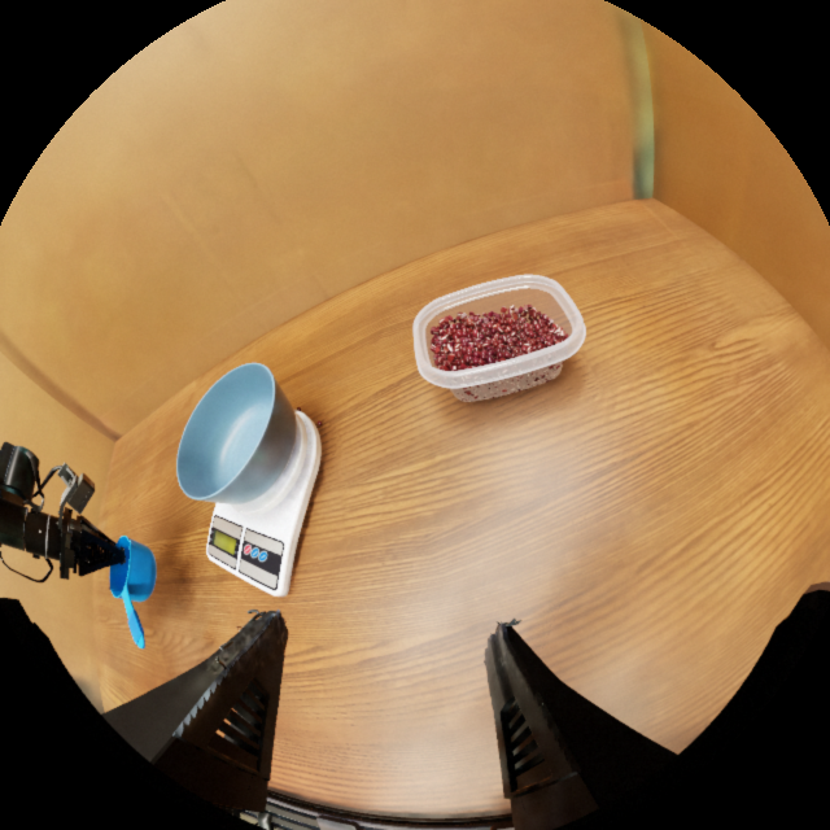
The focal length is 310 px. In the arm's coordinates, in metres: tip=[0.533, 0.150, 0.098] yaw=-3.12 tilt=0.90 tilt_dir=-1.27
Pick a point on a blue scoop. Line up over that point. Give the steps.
Blue scoop: pixel (134, 579)
Where the gripper would land: (471, 606)
Error right in the image ≈ -0.370 m
Error up in the image ≈ -0.027 m (measured in the arm's xy plane; from this camera angle, the point appears above the landing spot)
Image right, in the arm's axes = (cos(yaw), sin(yaw)) = (cos(-3.12), sin(-3.12)) = (-1.000, -0.022)
Image up, in the arm's axes = (-sin(yaw), cos(yaw)) = (0.022, -1.000)
Move = error right · image right + error up · image up = -0.370 · (-1.000, -0.022) + (-0.027) · (0.022, -1.000) = (0.369, 0.035) m
Goal = tip + move = (0.533, 0.150) + (0.369, 0.035) = (0.902, 0.185) m
Distance to move = √(0.369² + 0.035²) = 0.371 m
Lined up before the move (within 0.02 m)? 0.371 ≥ 0.02, so no
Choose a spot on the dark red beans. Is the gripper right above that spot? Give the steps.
Dark red beans: pixel (446, 362)
Where the gripper would land: (471, 606)
Error right in the image ≈ 0.004 m
Error up in the image ≈ 0.209 m
Image right, in the arm's axes = (cos(yaw), sin(yaw)) = (cos(-3.12), sin(-3.12)) = (-1.000, -0.022)
Image up, in the arm's axes = (-sin(yaw), cos(yaw)) = (0.022, -1.000)
Move = error right · image right + error up · image up = 0.004 · (-1.000, -0.022) + 0.209 · (0.022, -1.000) = (0.001, -0.209) m
Goal = tip + move = (0.533, 0.150) + (0.001, -0.209) = (0.534, -0.059) m
Distance to move = √(0.001² + (-0.209)²) = 0.209 m
Lined up (within 0.02 m)? 0.209 ≥ 0.02, so no
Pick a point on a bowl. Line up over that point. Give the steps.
Bowl: pixel (254, 406)
Where the gripper would land: (471, 606)
Error right in the image ≈ -0.254 m
Error up in the image ≈ 0.225 m
Image right, in the arm's axes = (cos(yaw), sin(yaw)) = (cos(-3.12), sin(-3.12)) = (-1.000, -0.022)
Image up, in the arm's axes = (-sin(yaw), cos(yaw)) = (0.022, -1.000)
Move = error right · image right + error up · image up = -0.254 · (-1.000, -0.022) + 0.225 · (0.022, -1.000) = (0.259, -0.219) m
Goal = tip + move = (0.533, 0.150) + (0.259, -0.219) = (0.792, -0.069) m
Distance to move = √(0.259² + (-0.219)²) = 0.339 m
Lined up before the move (within 0.02 m)? 0.339 ≥ 0.02, so no
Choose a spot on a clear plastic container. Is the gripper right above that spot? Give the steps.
Clear plastic container: pixel (520, 293)
Where the gripper would land: (471, 606)
Error right in the image ≈ 0.091 m
Error up in the image ≈ 0.288 m
Image right, in the arm's axes = (cos(yaw), sin(yaw)) = (cos(-3.12), sin(-3.12)) = (-1.000, -0.022)
Image up, in the arm's axes = (-sin(yaw), cos(yaw)) = (0.022, -1.000)
Move = error right · image right + error up · image up = 0.091 · (-1.000, -0.022) + 0.288 · (0.022, -1.000) = (-0.085, -0.290) m
Goal = tip + move = (0.533, 0.150) + (-0.085, -0.290) = (0.448, -0.140) m
Distance to move = √((-0.085)² + (-0.290)²) = 0.302 m
Lined up (within 0.02 m)? 0.302 ≥ 0.02, so no
